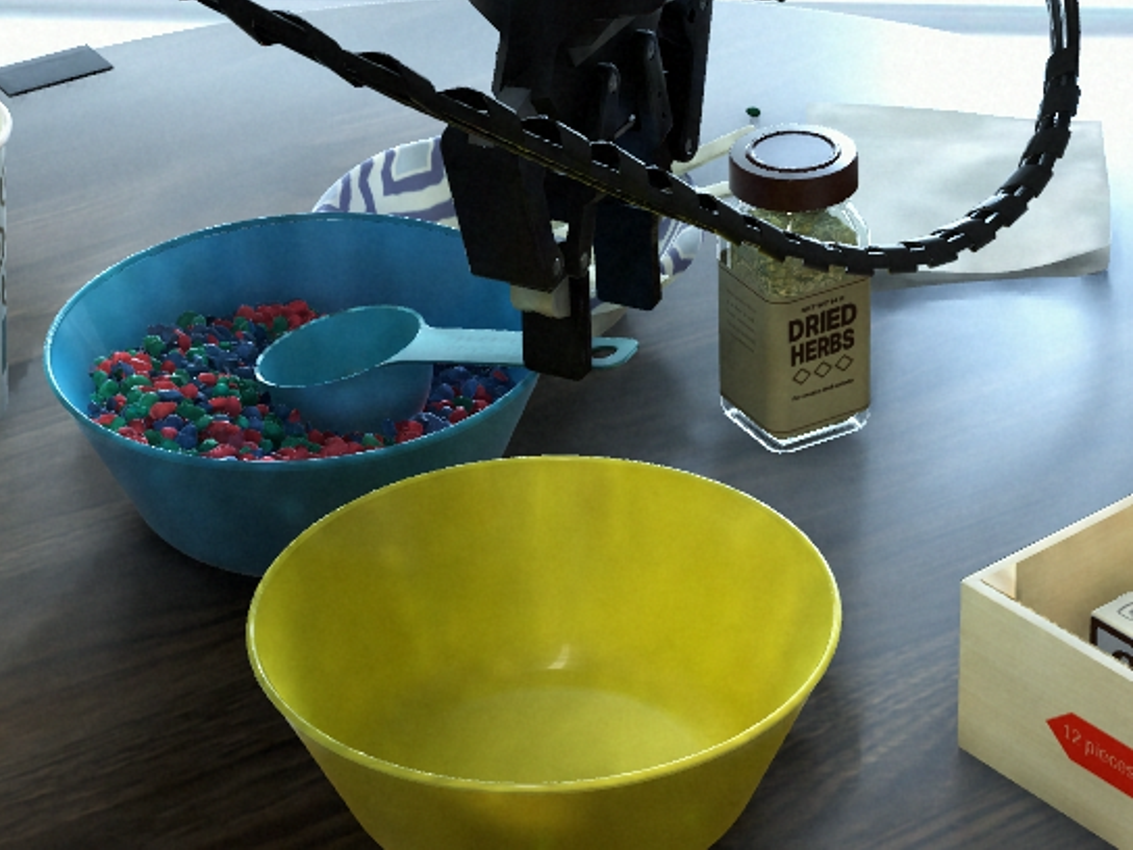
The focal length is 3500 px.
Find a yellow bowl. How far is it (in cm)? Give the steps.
Location: (652, 709)
Edges: (248, 653), (835, 653)
Size in pixels = 835 - 248 = 587 px
True size ≈ 17.3 cm
Distance = focal length * true size / size in pixels = 3500 * 17.3 / 587 = 103.2 cm
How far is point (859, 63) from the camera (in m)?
1.510
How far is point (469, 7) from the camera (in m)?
1.584
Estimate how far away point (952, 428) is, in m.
1.242
